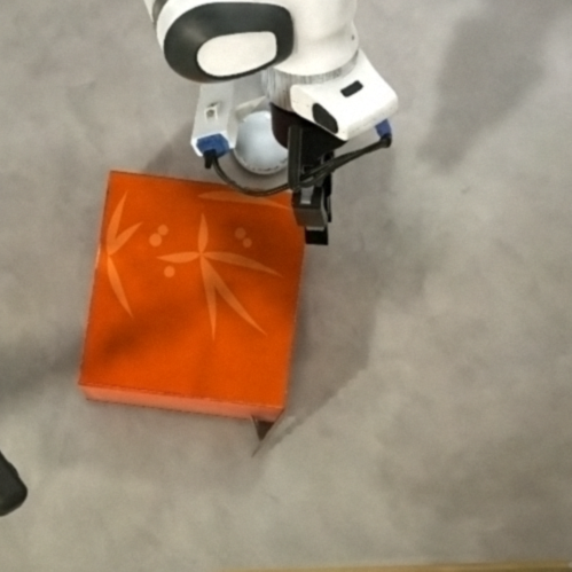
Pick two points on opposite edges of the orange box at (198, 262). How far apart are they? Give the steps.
Physical span: about 22.3 cm
Opposite edges: (180, 411), (208, 182)
Span in the image = sqrt((208 - 180)^2 + (411 - 182)^2) = 231 px
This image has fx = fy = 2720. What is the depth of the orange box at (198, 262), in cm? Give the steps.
Depth = focal length * physical span / span in the image = 2720 * 22.3 / 231 = 262.6 cm
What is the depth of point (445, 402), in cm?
267.8
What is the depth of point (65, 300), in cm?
271.0
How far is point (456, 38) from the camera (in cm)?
276.8
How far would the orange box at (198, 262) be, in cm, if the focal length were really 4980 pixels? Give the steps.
Depth = focal length * physical span / span in the image = 4980 * 22.3 / 231 = 480.8 cm
